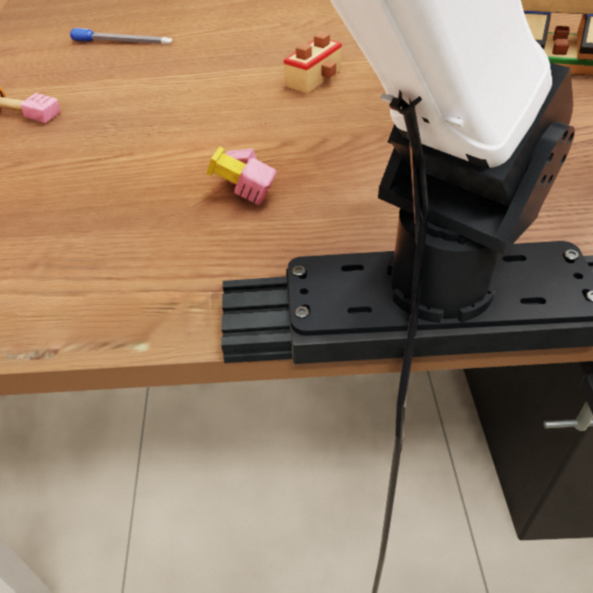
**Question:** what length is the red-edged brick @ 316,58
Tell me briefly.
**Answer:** Around 74 mm, longest side.

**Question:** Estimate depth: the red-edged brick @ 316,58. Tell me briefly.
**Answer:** 634 mm or so.

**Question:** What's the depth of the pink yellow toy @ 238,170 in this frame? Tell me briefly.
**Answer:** 512 mm or so.

